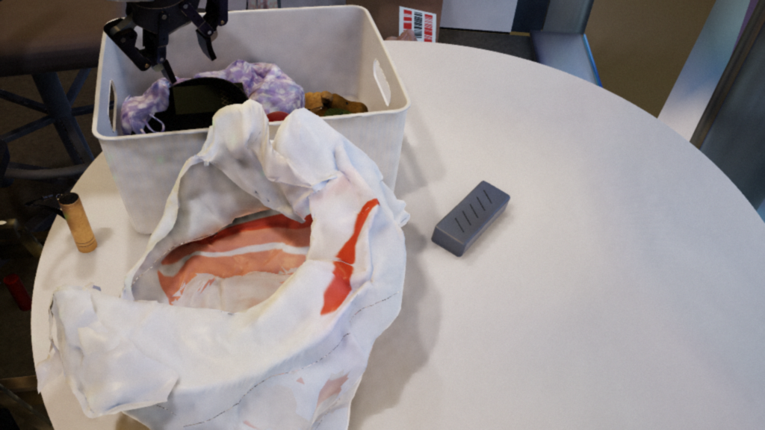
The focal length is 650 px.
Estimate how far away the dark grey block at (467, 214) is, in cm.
88.9
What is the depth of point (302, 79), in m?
1.065
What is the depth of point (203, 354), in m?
0.557
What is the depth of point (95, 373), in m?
0.529
